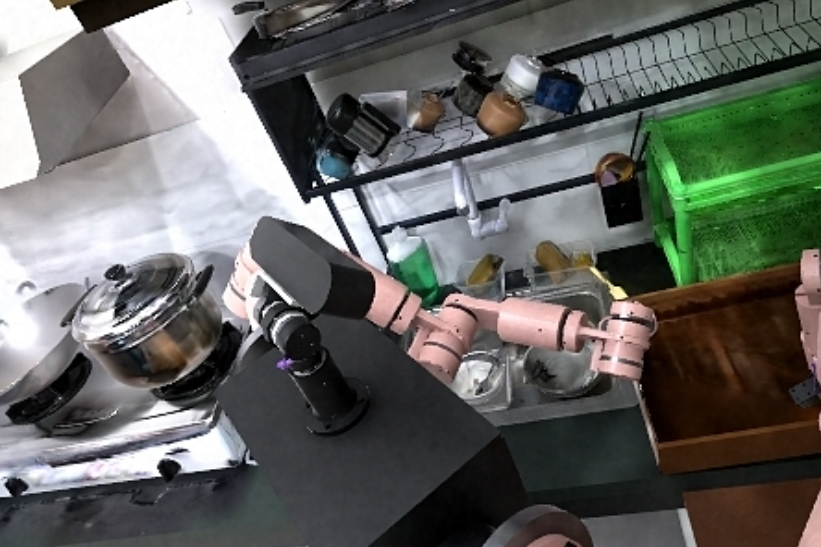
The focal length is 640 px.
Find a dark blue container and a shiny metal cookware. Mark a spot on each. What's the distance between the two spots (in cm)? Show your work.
Dark blue container: pixel (564, 87), depth ≈ 103.2 cm
Shiny metal cookware: pixel (108, 303), depth ≈ 128.4 cm
Difference in the image plane ≈ 93.2 cm
Depth difference = 128.4 - 103.2 = 25.2 cm
Distance = √(difference in the image plane² + depth difference²) = √(93.2² + 25.2²) = 96.5 cm
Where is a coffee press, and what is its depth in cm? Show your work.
Position in the image: (378, 135)
Edges: (332, 103), (395, 148)
Apparent size = √((395 - 332)² + (148 - 103)²) = 77 px
Real size ≈ 13.5 cm
Distance from the camera = focal length × real size / apparent size = 640 × 13.5 / 77 = 112.2 cm
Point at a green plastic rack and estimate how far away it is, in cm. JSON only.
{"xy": [805, 146], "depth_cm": 114.1}
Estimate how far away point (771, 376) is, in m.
1.073
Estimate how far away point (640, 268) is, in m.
1.454
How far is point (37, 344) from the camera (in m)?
1.645
